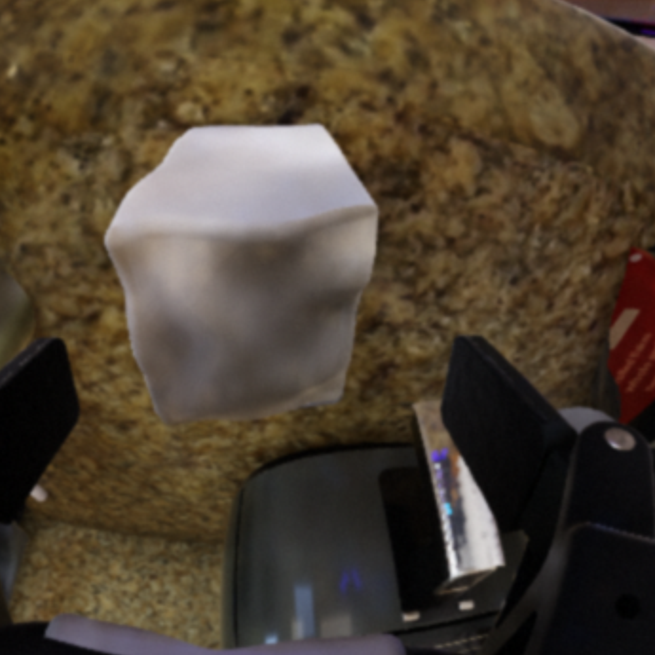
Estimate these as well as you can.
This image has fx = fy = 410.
Tell me the sideways offset of the white small box at x=232, y=285 relative to the end effector. Answer in mm.
=> Left 7 mm
To center the surface at x=390, y=629 on the gripper's axis, what sideways and vertical motion is required in mm?
=> Right 73 mm, then down 210 mm
I'm aiming for the surface at x=422, y=213: left or right from here?
=> Right
My hand camera: how far up or down to the white small box at x=232, y=285 from my aim in mm?
=> Up 13 mm
Tell me how much farther the gripper must advance to line up with the surface at x=390, y=629. Answer in mm.
=> About 25 mm
